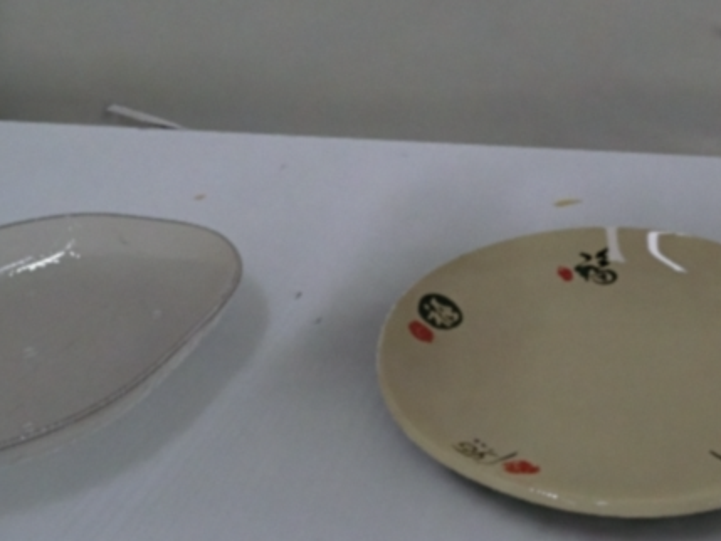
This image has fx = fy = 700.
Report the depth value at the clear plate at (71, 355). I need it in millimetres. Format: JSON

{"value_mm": 279}

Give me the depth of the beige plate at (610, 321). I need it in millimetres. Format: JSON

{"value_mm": 251}

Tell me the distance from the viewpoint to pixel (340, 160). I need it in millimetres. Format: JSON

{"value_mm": 426}

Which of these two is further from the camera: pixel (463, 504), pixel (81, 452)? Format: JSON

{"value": "pixel (81, 452)"}

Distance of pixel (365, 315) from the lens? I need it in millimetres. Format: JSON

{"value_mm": 282}

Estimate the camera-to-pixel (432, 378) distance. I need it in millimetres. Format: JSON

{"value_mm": 233}

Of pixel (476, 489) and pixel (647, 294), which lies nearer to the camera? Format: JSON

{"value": "pixel (476, 489)"}

